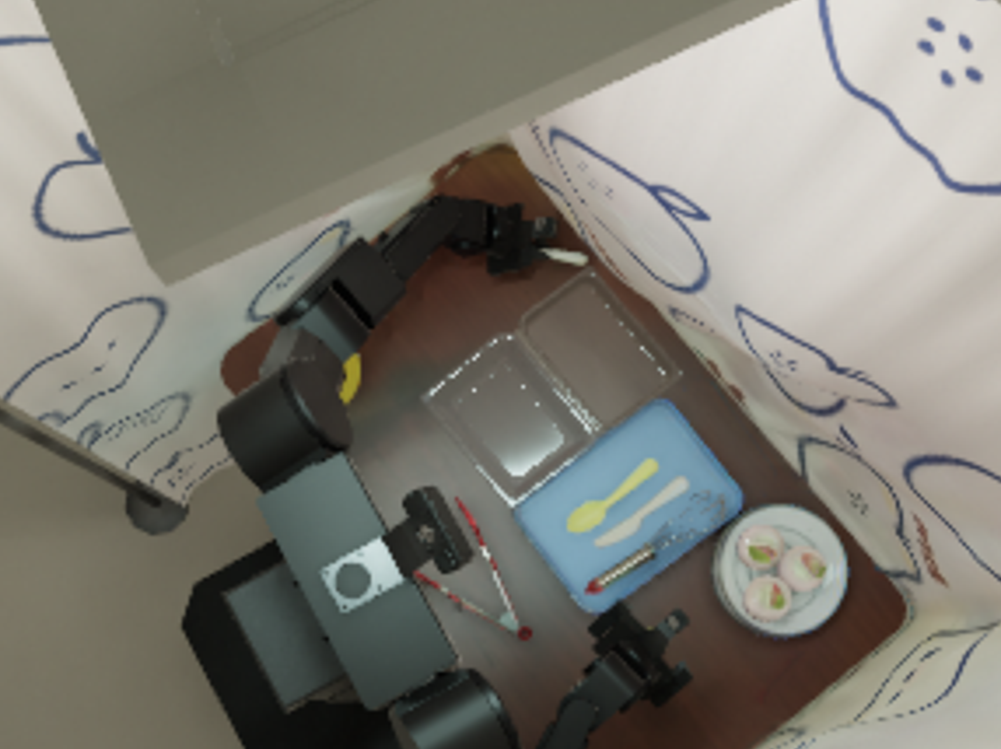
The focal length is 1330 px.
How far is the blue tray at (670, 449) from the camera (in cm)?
204.2
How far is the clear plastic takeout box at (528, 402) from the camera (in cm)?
208.3
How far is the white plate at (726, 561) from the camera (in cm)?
198.0
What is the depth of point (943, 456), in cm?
151.3
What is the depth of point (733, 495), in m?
2.035
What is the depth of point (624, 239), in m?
1.690
